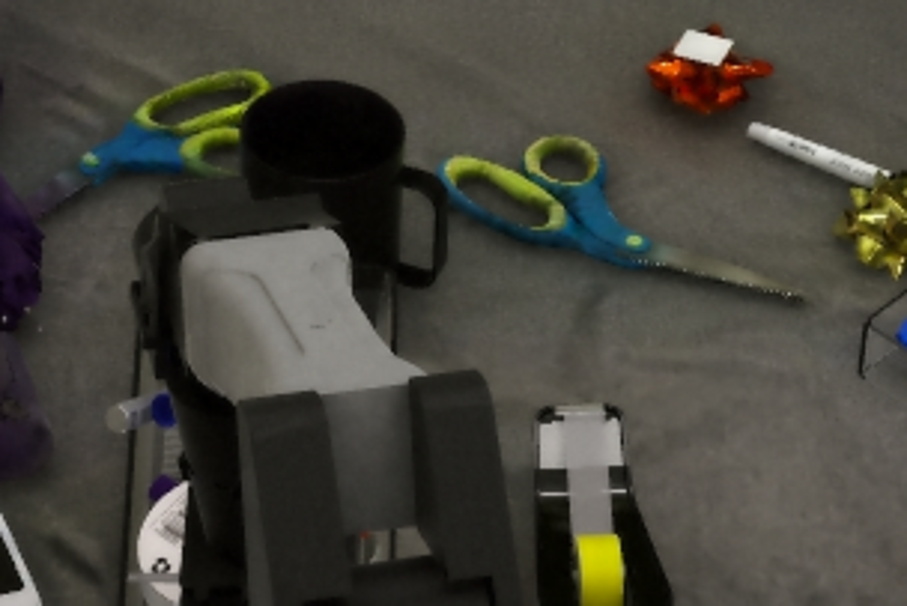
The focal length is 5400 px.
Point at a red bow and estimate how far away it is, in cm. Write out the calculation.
Pixel: (711, 64)
Opposite edges: (671, 45), (744, 101)
Size in pixels = √((744 - 671)² + (101 - 45)²) = 92 px
Real size ≈ 5.0 cm
Distance from the camera = focal length · real size / size in pixels = 5400 · 5.0 / 92 = 293.5 cm
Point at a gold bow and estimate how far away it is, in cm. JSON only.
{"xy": [905, 210], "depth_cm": 277.9}
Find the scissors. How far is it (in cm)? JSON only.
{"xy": [601, 237], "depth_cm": 277.9}
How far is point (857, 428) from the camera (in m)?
2.680
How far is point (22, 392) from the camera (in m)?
2.632
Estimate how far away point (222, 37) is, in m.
2.920
